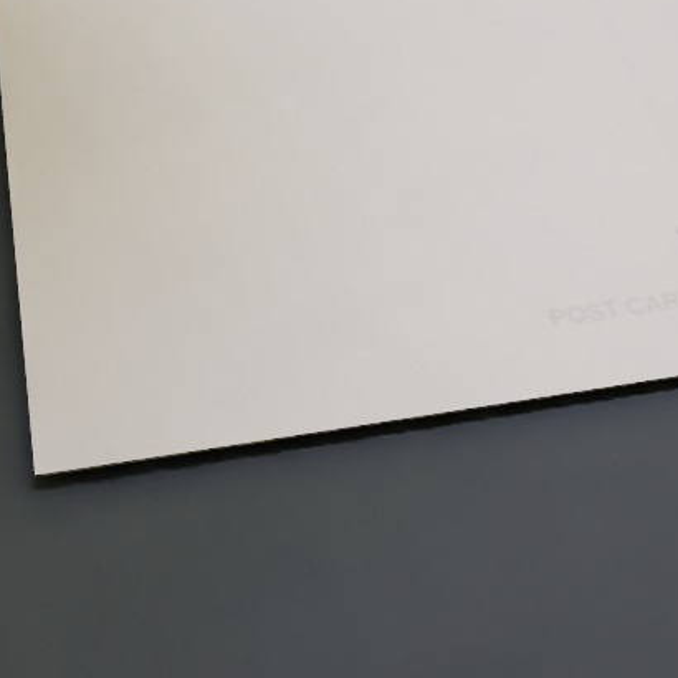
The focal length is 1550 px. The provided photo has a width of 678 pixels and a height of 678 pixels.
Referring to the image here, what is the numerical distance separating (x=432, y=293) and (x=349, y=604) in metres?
0.036

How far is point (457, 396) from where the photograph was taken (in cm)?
15.5

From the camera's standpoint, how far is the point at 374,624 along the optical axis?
141mm

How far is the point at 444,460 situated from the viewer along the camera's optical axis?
0.500 ft

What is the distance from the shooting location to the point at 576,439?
0.155m

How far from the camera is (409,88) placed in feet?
0.599

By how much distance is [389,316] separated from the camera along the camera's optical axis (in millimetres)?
160

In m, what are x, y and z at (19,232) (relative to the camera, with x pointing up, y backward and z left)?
(0.011, -0.165, 0.034)

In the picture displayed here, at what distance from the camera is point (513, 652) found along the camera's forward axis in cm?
14.0

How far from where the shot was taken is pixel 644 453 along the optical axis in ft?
0.505

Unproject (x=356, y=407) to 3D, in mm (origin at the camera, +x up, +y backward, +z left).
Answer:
(-7, -153, -2)
